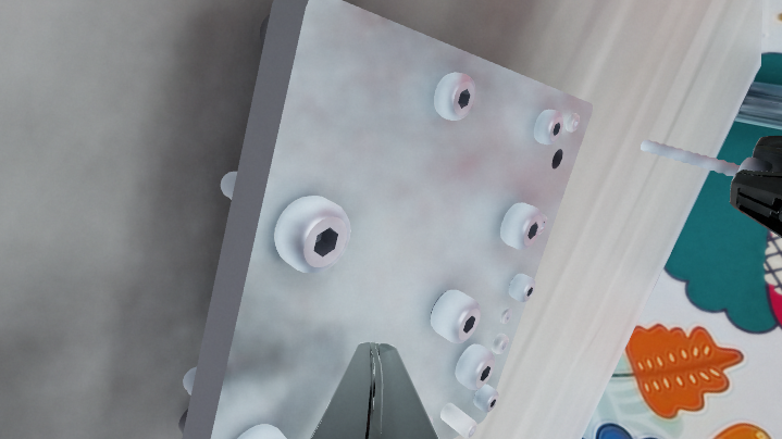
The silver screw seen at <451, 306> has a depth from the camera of 11.9 cm.
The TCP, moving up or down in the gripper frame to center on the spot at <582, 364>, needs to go 22.2 cm down.
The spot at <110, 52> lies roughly 7.7 cm from the fingertips.
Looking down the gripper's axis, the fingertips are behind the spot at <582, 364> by 22.6 cm.
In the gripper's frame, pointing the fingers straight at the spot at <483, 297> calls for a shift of 3.2 cm right and 1.8 cm down.
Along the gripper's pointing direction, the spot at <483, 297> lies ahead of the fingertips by 4.6 cm.
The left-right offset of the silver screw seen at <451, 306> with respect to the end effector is 1.9 cm right.
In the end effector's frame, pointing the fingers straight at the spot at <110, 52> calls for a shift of 4.9 cm left and 5.5 cm up.
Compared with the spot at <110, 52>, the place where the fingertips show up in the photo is lower.
